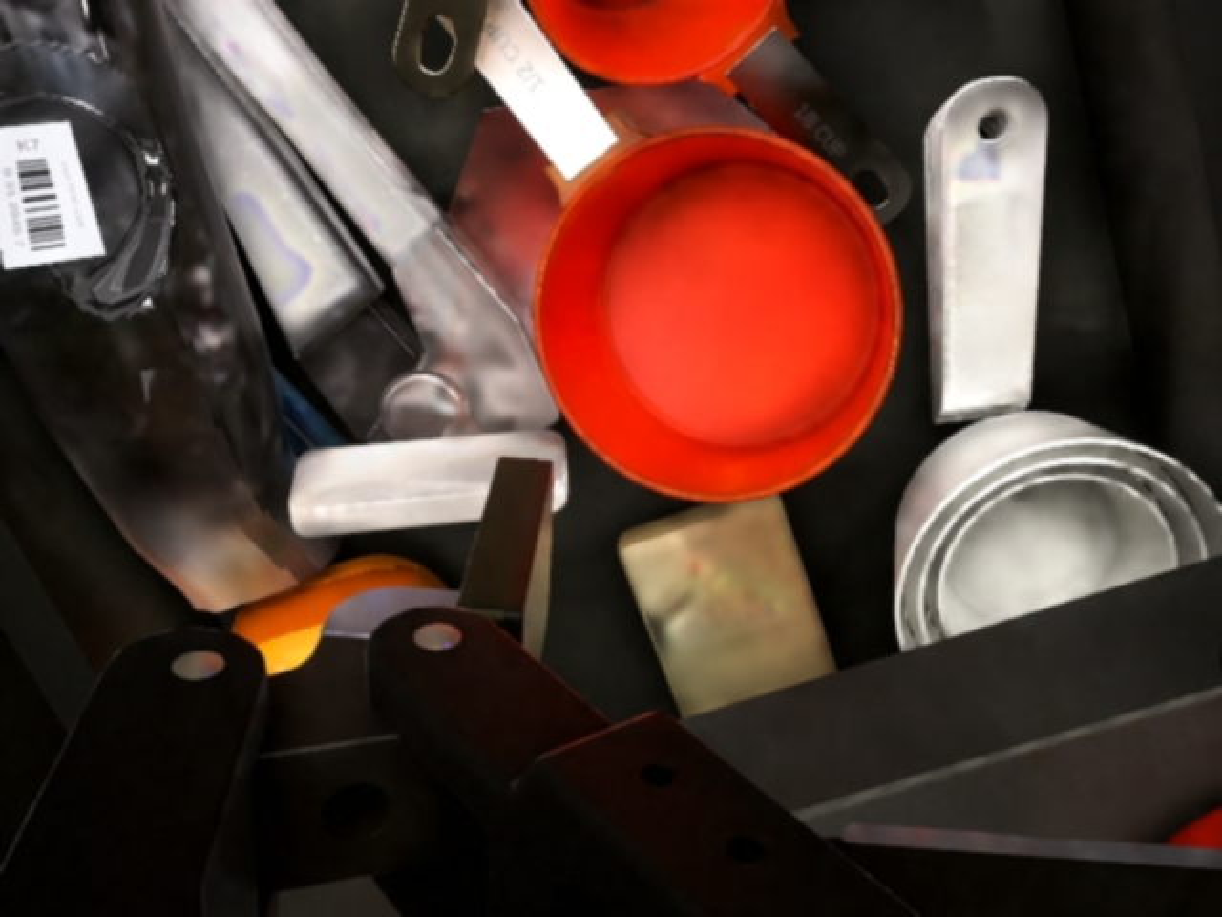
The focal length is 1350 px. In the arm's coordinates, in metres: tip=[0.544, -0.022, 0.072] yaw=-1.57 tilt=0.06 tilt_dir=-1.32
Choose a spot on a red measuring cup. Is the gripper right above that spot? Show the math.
Red measuring cup: at (757, 277)
Where the gripper would land: (743, 230)
Offset right in the picture ≈ 0.004 m
Offset up in the picture ≈ -0.010 m
Picture right, in the arm's axes = (cos(yaw), sin(yaw)) = (cos(-1.57), sin(-1.57)) = (0.001, -1.000)
Picture up, in the arm's axes = (-sin(yaw), cos(yaw)) = (1.000, 0.001)
Move = offset right * picture right + offset up * picture up = 0.004 * (0.001, -1.000) + (-0.010) * (1.000, 0.001) = (-0.010, -0.004) m
Target = tip + move = (0.544, -0.022) + (-0.010, -0.004) = (0.534, -0.026) m
Distance to move = sqrt((-0.010)^2 + (-0.004)^2) = 0.011 m
Lined up (within 0.02 m)? 0.011 < 0.02, so yes
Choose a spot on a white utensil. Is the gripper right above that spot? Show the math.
White utensil: at (411, 463)
Where the gripper would land: (743, 230)
Offset right in the picture ≈ -0.073 m
Offset up in the picture ≈ -0.053 m
Picture right, in the arm's axes = (cos(yaw), sin(yaw)) = (cos(-1.57), sin(-1.57)) = (0.001, -1.000)
Picture up, in the arm's axes = (-sin(yaw), cos(yaw)) = (1.000, 0.001)
Move = offset right * picture right + offset up * picture up = -0.073 * (0.001, -1.000) + (-0.053) * (1.000, 0.001) = (-0.053, 0.073) m
Target = tip + move = (0.544, -0.022) + (-0.053, 0.073) = (0.491, 0.051) m
Distance to move = sqrt((-0.053)^2 + 0.073^2) = 0.090 m
Lined up (within 0.02 m)? 0.090 >= 0.02, so no
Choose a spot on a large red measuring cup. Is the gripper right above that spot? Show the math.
Large red measuring cup: at (468, 21)
Where the gripper would land: (743, 230)
Offset right in the picture ≈ -0.062 m
Offset up in the picture ≈ 0.042 m
Picture right, in the arm's axes = (cos(yaw), sin(yaw)) = (cos(-1.57), sin(-1.57)) = (0.001, -1.000)
Picture up, in the arm's axes = (-sin(yaw), cos(yaw)) = (1.000, 0.001)
Move = offset right * picture right + offset up * picture up = -0.062 * (0.001, -1.000) + 0.042 * (1.000, 0.001) = (0.042, 0.062) m
Target = tip + move = (0.544, -0.022) + (0.042, 0.062) = (0.586, 0.040) m
Distance to move = sqrt(0.042^2 + 0.062^2) = 0.075 m
Lined up (within 0.02 m)? 0.075 >= 0.02, so no
